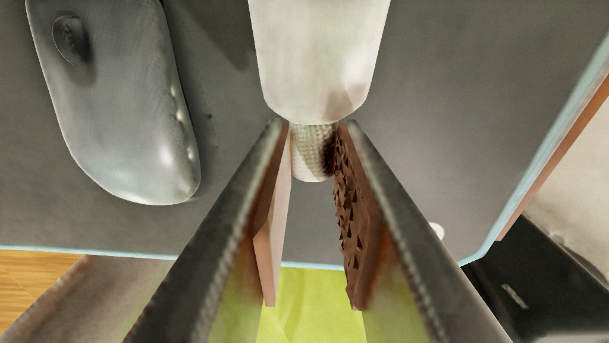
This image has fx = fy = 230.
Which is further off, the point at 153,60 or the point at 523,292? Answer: point at 523,292
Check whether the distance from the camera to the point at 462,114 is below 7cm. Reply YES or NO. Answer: NO
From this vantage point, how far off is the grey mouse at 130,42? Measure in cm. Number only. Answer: 9.5
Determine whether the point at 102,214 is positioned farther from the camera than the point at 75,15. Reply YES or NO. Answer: YES
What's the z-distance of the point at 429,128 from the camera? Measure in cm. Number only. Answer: 12.9
